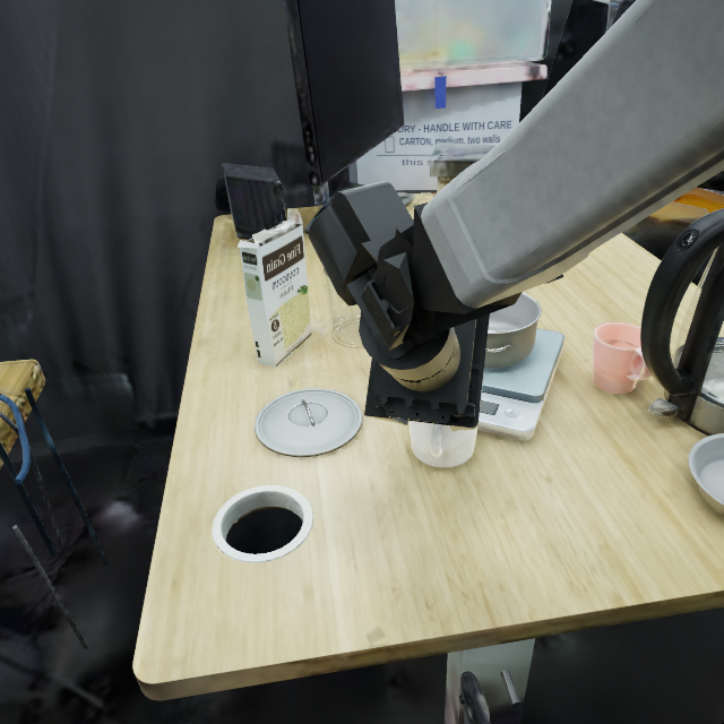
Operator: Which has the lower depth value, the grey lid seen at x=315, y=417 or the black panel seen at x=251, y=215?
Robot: The grey lid is the nearer one.
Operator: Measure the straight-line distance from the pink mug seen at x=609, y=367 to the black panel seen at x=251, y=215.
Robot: Around 72.1 centimetres, point to point.
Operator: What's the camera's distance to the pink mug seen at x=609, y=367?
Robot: Approximately 68.4 centimetres.
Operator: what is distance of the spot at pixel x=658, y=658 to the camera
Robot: Approximately 124.8 centimetres.
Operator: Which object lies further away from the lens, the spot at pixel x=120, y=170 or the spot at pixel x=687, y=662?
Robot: The spot at pixel x=120, y=170 is the farther one.
